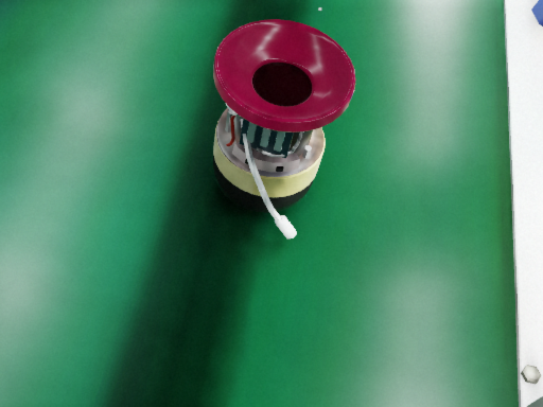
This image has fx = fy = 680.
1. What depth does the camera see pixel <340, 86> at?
14.4 inches
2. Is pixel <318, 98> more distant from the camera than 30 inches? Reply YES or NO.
NO
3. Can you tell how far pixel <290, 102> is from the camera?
14.4 inches
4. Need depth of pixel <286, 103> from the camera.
14.4 inches
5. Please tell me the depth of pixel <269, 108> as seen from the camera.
14.0 inches
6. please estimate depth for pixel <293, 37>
15.1 inches
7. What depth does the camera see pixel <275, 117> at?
13.4 inches
